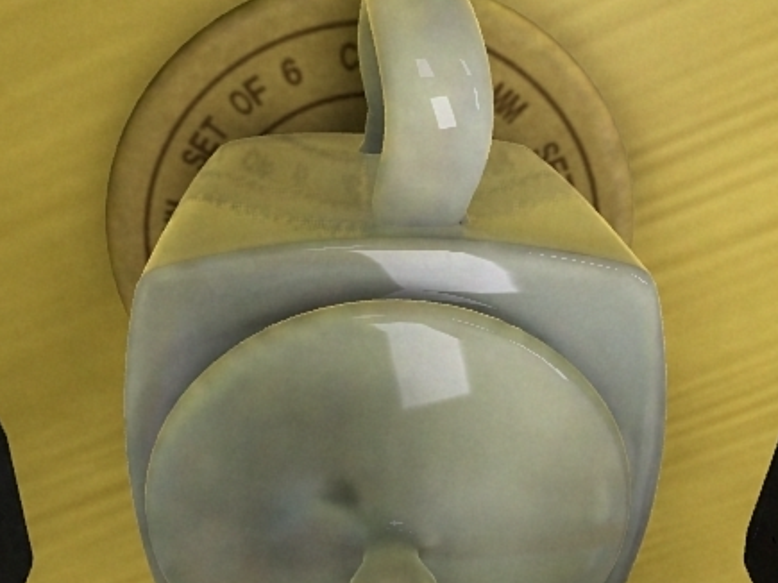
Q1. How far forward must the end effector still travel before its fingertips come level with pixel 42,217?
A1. 7.2 centimetres

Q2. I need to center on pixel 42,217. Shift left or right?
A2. left

